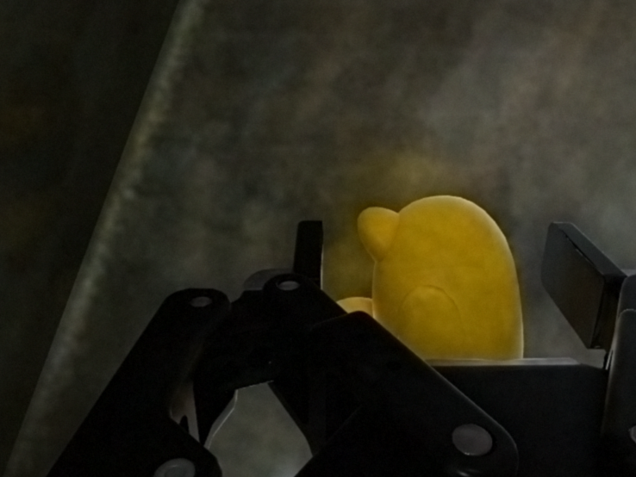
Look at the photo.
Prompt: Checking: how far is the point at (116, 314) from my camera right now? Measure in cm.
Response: 18.8 cm

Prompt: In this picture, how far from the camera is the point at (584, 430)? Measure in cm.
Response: 8.2 cm

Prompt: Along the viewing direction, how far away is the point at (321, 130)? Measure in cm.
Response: 17.3 cm

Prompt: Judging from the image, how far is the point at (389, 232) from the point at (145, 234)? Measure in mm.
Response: 86 mm

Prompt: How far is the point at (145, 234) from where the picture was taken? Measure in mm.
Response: 181 mm

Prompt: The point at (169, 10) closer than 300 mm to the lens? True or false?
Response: true

